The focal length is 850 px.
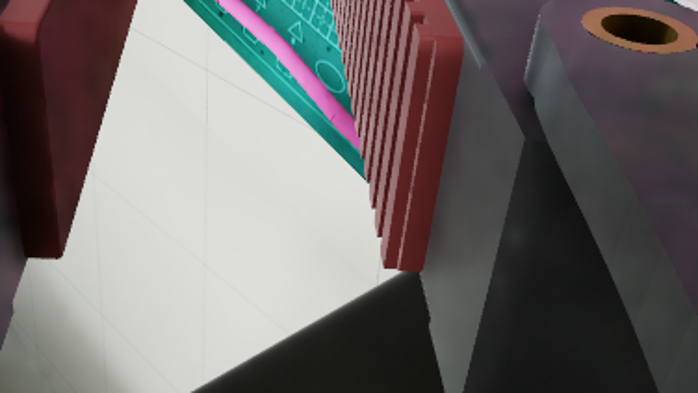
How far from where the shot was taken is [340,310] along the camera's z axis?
0.642 meters

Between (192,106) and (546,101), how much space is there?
172.9 centimetres

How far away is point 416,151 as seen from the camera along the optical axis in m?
0.065

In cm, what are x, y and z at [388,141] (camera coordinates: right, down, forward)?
(0.3, -0.5, 7.0)

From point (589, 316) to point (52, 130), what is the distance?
1.54 inches

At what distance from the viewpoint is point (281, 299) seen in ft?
5.696

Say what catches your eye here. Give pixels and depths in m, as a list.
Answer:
- pink pipe cleaner (292, 56): 0.309 m

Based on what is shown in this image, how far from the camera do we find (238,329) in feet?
6.228

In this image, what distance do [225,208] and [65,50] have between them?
172.3cm

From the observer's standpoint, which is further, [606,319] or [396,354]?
[396,354]

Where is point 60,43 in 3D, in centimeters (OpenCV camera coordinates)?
(-2.2, -1.2, 6.3)

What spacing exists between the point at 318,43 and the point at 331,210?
1.221 meters

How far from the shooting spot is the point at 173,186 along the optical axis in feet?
6.221

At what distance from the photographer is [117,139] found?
6.614ft

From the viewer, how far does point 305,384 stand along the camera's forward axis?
1.915 feet

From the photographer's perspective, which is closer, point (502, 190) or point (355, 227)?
point (502, 190)

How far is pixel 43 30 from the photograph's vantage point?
0.057 meters

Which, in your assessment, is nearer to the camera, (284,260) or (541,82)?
(541,82)
